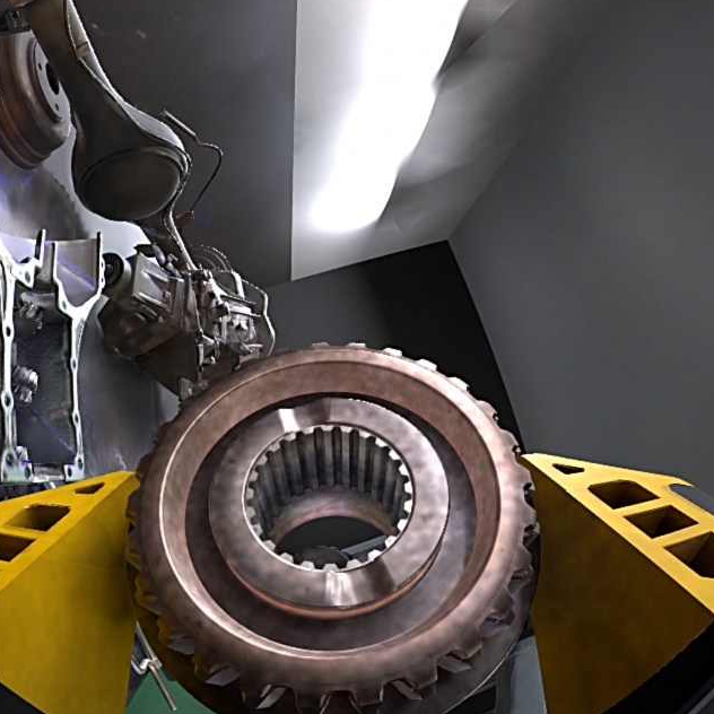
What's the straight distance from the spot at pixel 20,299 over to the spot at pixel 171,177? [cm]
50.7 centimeters or so.
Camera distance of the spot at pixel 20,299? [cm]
Estimated at 31.2 centimeters.
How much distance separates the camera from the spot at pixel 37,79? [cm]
45.0 centimeters, roughly.
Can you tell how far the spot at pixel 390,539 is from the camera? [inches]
It's 2.7 inches away.
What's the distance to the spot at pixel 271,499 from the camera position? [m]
Depth: 0.087 meters.
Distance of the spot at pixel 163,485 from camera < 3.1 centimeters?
No
